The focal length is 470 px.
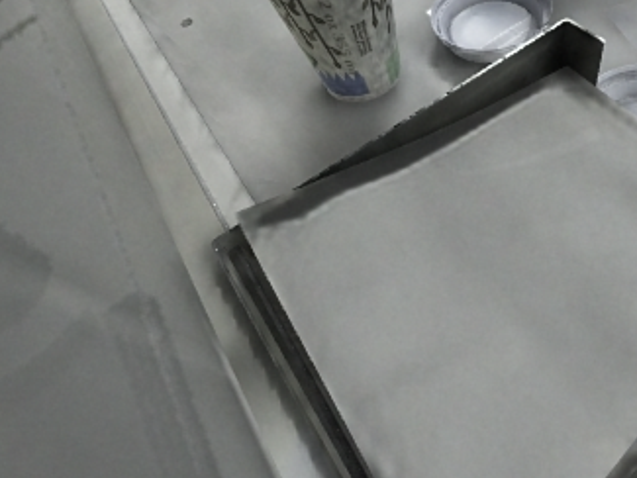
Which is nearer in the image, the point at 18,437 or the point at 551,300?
the point at 18,437

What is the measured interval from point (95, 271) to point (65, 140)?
61 mm

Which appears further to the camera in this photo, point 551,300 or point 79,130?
point 79,130

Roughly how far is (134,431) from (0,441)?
1.08 inches

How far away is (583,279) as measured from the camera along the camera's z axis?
0.140 m

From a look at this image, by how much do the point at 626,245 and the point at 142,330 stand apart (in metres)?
0.146

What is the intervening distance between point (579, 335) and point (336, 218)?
0.090 m

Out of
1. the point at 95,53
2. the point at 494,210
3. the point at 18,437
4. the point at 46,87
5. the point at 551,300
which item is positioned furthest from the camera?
the point at 95,53

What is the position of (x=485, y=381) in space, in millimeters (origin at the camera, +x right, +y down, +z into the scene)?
(49, 40, 129)

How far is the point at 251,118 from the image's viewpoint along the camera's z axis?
0.376 metres

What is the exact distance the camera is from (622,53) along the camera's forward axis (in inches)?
10.94

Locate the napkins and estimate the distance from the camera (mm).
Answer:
(539, 216), 158 mm

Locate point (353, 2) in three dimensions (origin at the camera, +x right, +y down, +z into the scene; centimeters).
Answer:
(2.5, -14.0, 26.8)

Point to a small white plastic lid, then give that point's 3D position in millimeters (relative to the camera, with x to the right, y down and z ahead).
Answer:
[506,20], at (150, -172, 326)

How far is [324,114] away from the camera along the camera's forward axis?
13.85 inches

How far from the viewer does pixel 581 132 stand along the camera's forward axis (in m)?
0.170

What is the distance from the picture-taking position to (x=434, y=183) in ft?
0.571

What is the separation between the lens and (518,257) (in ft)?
0.496

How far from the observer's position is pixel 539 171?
16.7cm
